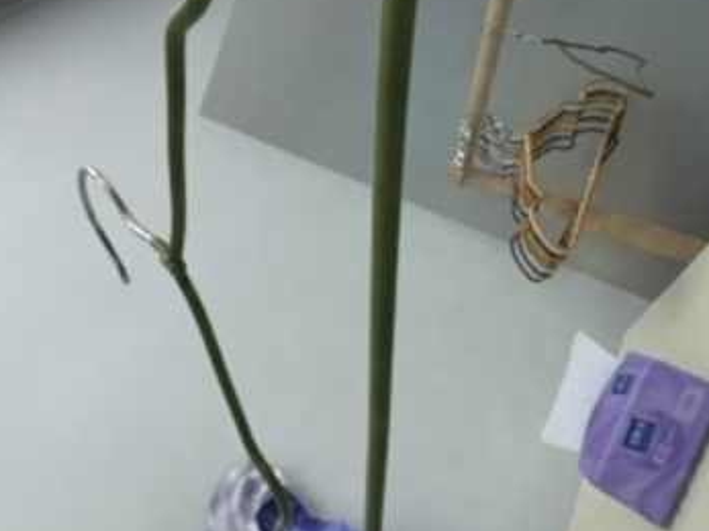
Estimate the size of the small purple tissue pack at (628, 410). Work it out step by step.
True span: about 11.8 cm
Endpoints: (594, 486), (653, 358)
Span in the image = sqrt((653 - 594)^2 + (486 - 358)^2) = 141 px
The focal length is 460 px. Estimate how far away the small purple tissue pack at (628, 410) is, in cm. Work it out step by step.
Depth = focal length * true span / span in the image = 460 * 11.8 / 141 = 38.5 cm
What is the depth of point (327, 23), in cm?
101.5
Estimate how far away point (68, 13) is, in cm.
152.4
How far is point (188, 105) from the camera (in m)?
1.183
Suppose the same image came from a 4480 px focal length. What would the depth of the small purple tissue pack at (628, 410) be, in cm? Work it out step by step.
Depth = focal length * true span / span in the image = 4480 * 11.8 / 141 = 374.9 cm
